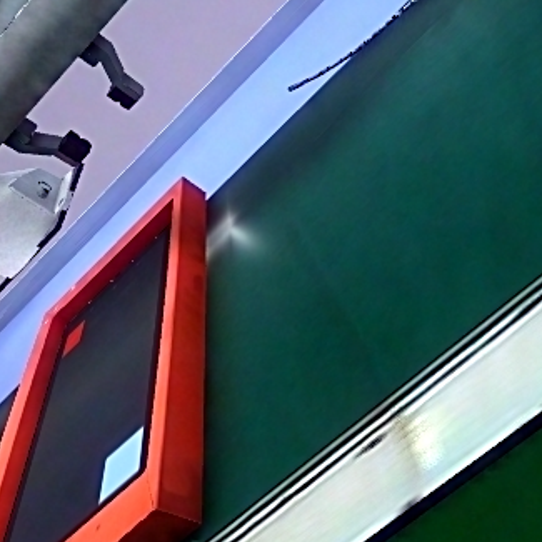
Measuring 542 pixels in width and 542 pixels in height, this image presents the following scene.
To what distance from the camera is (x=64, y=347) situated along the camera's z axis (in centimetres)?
55.9

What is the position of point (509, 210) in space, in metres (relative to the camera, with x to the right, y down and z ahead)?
(0.111, -0.029, 0.247)

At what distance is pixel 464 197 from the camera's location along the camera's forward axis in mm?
274

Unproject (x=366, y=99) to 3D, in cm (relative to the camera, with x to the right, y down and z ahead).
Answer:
(7.2, -13.0, 39.8)

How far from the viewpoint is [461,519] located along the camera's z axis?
21.7 cm

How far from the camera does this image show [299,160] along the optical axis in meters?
0.431

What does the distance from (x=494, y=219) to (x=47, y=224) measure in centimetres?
82.9

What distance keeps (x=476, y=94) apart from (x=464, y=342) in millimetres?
152

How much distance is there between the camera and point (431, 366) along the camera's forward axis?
24.6 centimetres

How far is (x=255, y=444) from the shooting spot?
31.4 cm

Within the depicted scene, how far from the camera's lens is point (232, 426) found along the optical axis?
33.7 cm

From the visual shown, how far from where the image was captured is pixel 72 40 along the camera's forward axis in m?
0.342

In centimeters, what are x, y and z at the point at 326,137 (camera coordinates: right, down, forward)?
(4.4, -10.4, 41.6)

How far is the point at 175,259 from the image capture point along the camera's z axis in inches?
17.32
